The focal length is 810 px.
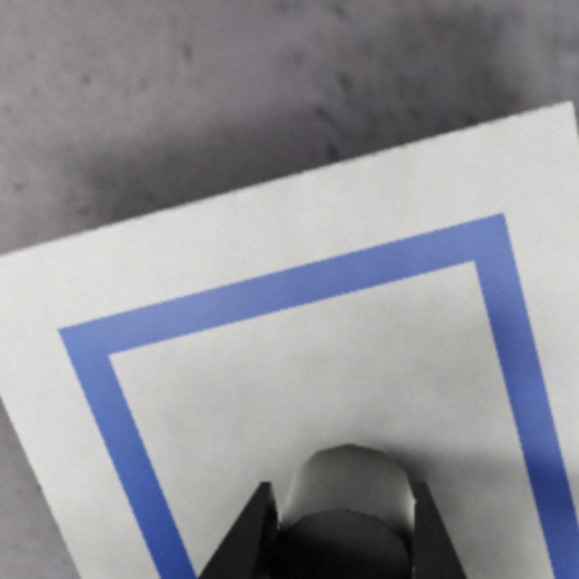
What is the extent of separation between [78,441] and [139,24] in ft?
0.249

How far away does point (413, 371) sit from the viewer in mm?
124

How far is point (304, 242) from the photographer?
12.0 centimetres

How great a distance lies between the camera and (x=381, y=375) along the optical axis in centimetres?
12.5

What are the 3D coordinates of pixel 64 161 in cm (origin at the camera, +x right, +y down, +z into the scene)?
(-4.3, -2.5, 16.5)

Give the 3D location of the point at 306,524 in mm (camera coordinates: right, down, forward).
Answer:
(3, 32, 112)

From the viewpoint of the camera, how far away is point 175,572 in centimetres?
14.0

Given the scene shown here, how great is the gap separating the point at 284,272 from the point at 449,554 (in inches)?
1.84

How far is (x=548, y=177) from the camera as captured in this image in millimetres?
112

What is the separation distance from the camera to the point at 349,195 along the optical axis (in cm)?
11.7

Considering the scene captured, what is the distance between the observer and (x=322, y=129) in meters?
0.156

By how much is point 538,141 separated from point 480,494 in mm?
57

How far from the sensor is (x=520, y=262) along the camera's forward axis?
116mm

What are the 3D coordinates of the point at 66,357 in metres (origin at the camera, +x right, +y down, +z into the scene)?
(-0.034, 0.011, 0.131)

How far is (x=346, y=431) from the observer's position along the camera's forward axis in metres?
0.128
